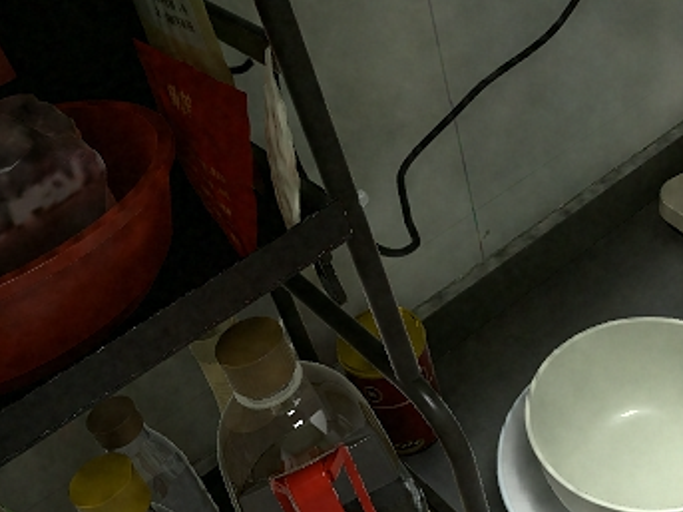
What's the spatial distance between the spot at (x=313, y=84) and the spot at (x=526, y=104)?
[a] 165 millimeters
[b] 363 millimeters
b
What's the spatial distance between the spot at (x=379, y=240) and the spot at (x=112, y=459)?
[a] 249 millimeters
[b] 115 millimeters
a
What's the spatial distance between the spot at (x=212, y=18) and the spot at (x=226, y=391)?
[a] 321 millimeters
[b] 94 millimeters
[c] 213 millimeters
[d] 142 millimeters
c
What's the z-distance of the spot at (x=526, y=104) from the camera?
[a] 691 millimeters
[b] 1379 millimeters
a
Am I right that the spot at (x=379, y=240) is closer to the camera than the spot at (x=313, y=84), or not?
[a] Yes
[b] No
b
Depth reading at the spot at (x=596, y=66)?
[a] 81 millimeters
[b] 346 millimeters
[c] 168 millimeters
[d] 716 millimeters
d
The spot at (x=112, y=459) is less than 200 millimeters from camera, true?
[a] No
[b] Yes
a
